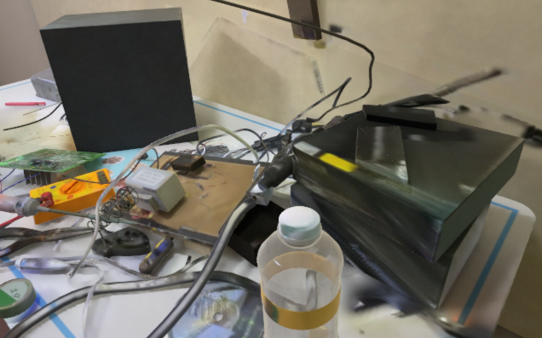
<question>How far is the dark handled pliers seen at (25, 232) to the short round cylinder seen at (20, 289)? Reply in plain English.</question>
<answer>The Euclidean distance from the dark handled pliers seen at (25, 232) to the short round cylinder seen at (20, 289) measures 13.9 cm.</answer>
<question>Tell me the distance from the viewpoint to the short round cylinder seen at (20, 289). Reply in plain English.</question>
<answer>From the viewpoint of this photo, the short round cylinder seen at (20, 289) is 49.8 cm away.</answer>
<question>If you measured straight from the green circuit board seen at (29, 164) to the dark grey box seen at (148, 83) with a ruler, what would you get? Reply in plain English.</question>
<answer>The actual distance between the green circuit board seen at (29, 164) and the dark grey box seen at (148, 83) is close to 27.0 cm.</answer>
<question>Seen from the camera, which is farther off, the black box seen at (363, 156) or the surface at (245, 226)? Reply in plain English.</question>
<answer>Between the surface at (245, 226) and the black box seen at (363, 156), the one that lies farther from the camera is the surface at (245, 226).</answer>
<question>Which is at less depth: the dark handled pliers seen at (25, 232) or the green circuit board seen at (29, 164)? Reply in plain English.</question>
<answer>Measured from the camera, the closer of the dark handled pliers seen at (25, 232) and the green circuit board seen at (29, 164) is the dark handled pliers.</answer>
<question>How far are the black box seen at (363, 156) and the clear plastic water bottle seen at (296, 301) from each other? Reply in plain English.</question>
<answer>The direct distance between the black box seen at (363, 156) and the clear plastic water bottle seen at (296, 301) works out to 22.3 cm.</answer>
